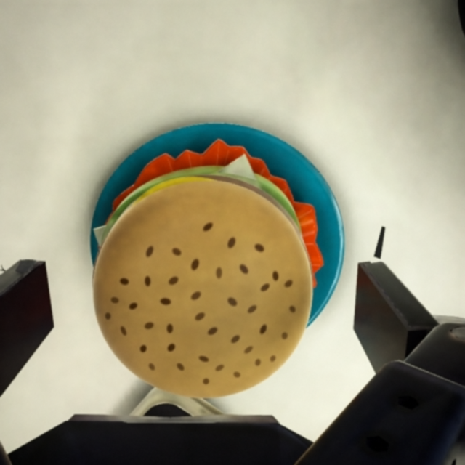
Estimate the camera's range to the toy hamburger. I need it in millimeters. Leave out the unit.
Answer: 113
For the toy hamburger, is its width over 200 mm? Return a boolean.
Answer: false
